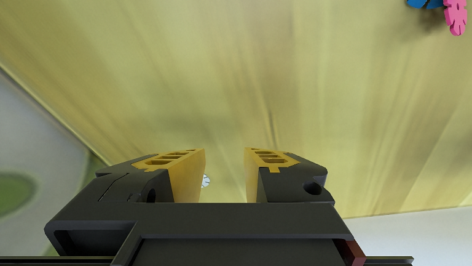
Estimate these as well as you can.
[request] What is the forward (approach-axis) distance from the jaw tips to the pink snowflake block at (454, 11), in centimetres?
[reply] About 1 centimetre.
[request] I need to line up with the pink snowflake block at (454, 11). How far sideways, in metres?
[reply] Right by 0.14 metres.
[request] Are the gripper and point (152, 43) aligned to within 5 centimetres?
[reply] No.
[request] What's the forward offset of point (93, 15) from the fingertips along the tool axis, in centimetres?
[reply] About 3 centimetres.
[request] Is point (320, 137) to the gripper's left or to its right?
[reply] Right.
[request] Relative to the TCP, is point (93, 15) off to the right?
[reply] No.
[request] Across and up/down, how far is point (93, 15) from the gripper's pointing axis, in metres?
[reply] Move 0.09 metres to the left and 0.10 metres up.
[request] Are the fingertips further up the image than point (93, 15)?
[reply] No.
